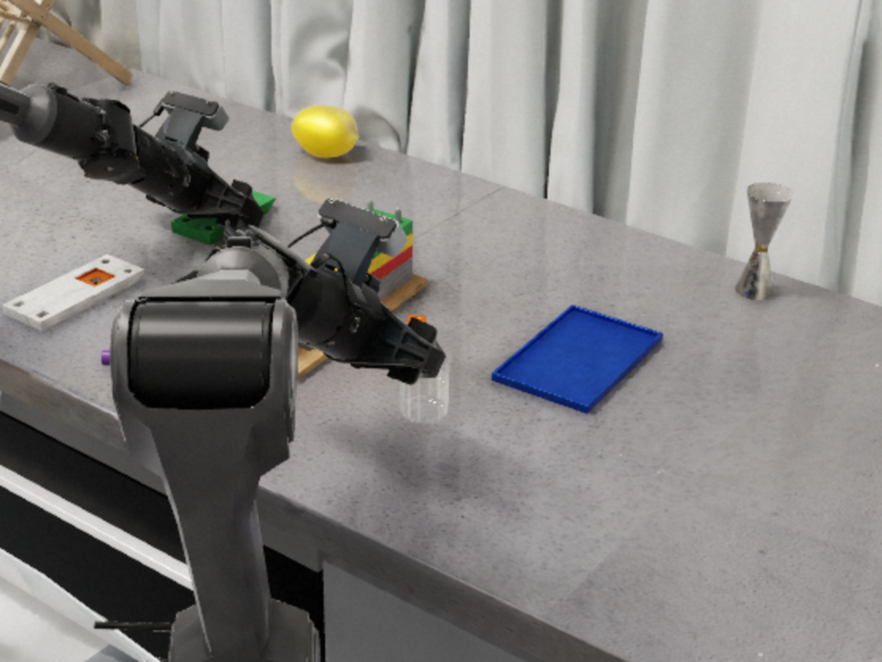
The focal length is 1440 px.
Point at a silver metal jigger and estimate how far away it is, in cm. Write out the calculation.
Position in the image: (766, 200)
Opposite edges: (756, 299), (771, 182)
Size in pixels = sqrt((771 - 756)^2 + (299 - 182)^2) = 118 px
Actual size: about 12.1 cm
Distance from the camera = focal length * actual size / size in pixels = 1440 * 12.1 / 118 = 147.7 cm
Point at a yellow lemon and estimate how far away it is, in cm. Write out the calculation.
Position in the image: (318, 129)
Opposite edges: (291, 130), (356, 130)
Size in pixels = 356 - 291 = 65 px
Actual size: about 8.1 cm
Distance from the camera = focal length * actual size / size in pixels = 1440 * 8.1 / 65 = 179.4 cm
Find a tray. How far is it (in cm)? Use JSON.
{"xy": [568, 373], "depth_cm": 136.5}
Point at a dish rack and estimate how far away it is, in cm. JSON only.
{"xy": [102, 59], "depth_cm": 192.4}
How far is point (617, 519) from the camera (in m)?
1.183
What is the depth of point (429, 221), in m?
1.647
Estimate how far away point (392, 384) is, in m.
1.351
